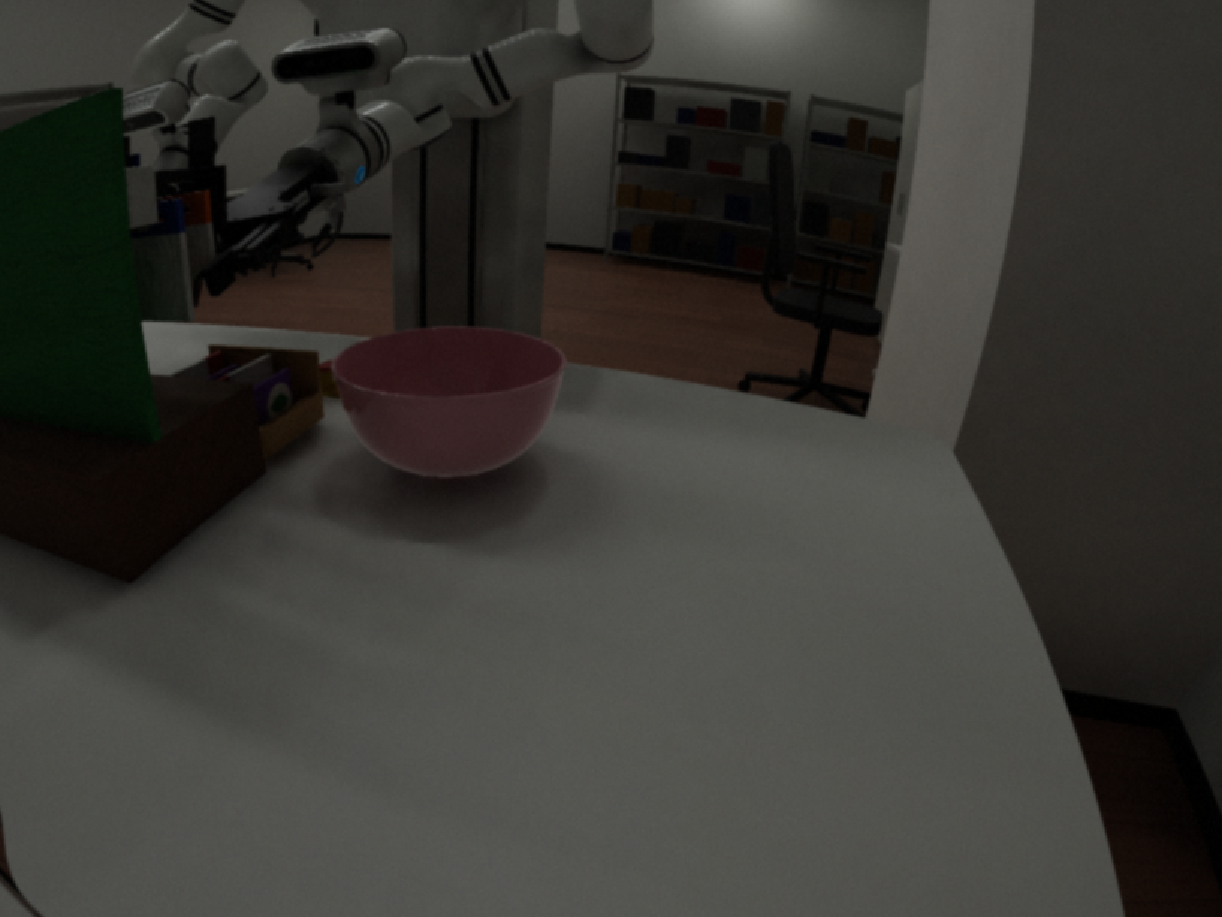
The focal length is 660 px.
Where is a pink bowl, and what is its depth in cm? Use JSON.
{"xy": [471, 430], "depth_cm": 35.6}
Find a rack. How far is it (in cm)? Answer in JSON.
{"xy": [45, 314], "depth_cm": 28.0}
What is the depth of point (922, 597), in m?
0.330
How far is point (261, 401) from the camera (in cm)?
42.0
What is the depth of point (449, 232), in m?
0.836
